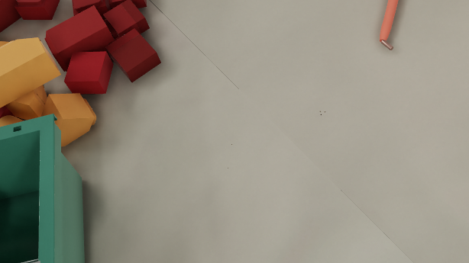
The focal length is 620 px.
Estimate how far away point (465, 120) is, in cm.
46.5
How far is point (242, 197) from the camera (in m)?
0.47
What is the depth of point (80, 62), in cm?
53.8
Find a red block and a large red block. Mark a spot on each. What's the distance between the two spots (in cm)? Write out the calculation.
Red block: at (126, 46), depth: about 54.9 cm
Large red block: at (85, 32), depth: about 54.6 cm
Gap across the image: about 3.7 cm
Depth gap = 54.9 - 54.6 = 0.3 cm
Distance = sqrt(gap across the image^2 + depth gap^2) = sqrt(3.7^2 + 0.3^2) = 3.7 cm
